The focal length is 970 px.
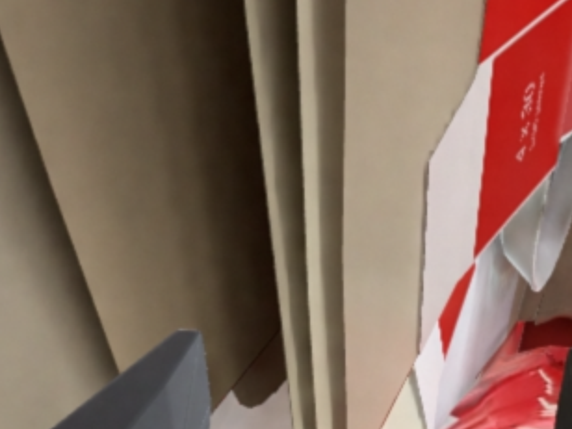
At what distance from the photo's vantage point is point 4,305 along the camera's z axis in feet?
0.575

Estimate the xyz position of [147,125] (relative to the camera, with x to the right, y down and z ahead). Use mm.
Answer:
(-25, -16, 188)

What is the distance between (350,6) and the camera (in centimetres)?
18.1

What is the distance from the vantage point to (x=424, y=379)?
396 mm

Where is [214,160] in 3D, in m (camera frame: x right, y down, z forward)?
(-0.014, -0.011, 0.209)

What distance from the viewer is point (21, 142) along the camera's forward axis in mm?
171

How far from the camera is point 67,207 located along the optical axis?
0.173 metres

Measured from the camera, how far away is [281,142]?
189 mm

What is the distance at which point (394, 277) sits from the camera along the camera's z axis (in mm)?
254

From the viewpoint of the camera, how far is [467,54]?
0.907 feet

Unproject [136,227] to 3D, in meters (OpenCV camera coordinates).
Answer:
(-0.028, 0.003, 0.191)

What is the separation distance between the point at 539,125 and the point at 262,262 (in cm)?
16.3

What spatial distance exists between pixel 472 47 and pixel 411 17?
66 millimetres

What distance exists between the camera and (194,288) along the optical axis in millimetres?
212
